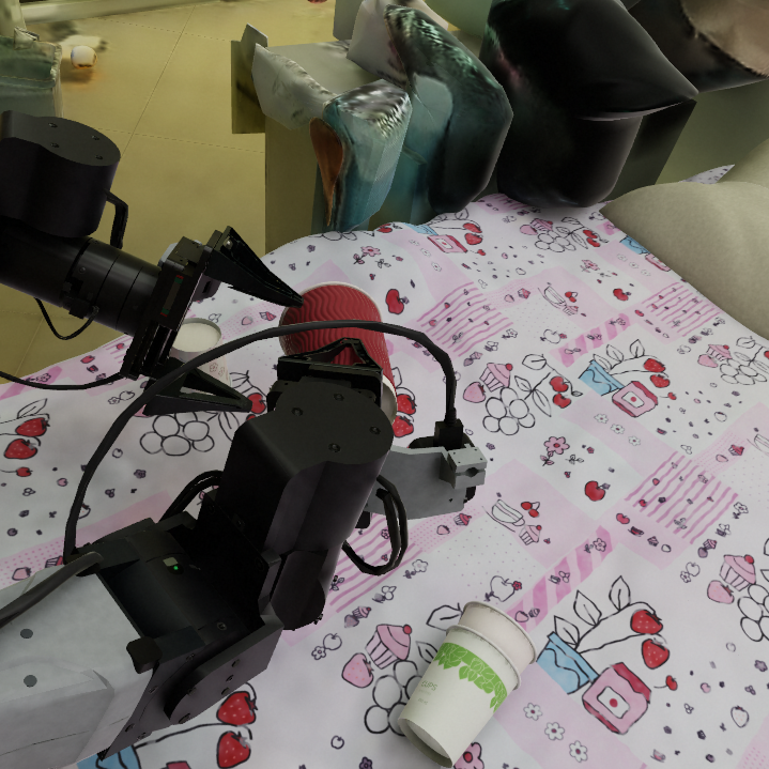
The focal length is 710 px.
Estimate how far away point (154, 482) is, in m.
0.677
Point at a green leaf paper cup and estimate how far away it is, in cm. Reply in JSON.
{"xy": [446, 712], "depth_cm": 53.3}
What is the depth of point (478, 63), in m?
1.003
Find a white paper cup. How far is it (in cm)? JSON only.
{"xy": [478, 619], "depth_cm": 58.4}
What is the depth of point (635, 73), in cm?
98.2
